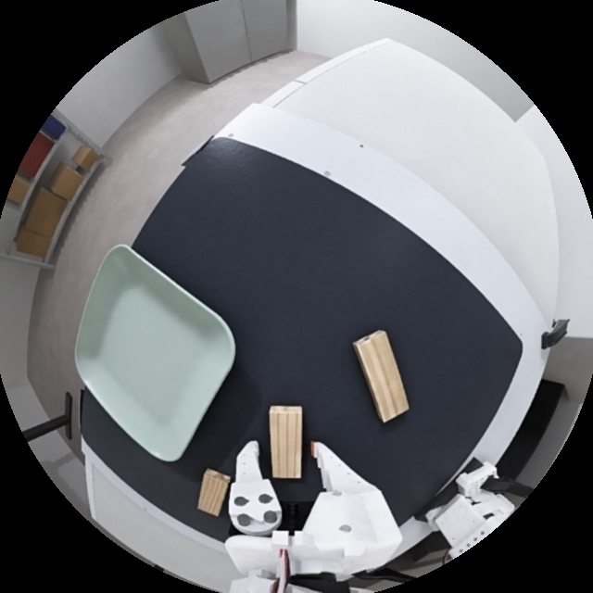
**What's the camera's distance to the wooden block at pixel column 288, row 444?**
0.122m

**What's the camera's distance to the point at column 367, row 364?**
0.125m

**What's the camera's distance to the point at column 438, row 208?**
0.145m

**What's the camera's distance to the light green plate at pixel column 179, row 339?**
0.131m

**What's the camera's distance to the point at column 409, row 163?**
0.156m

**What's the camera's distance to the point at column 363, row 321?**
0.137m

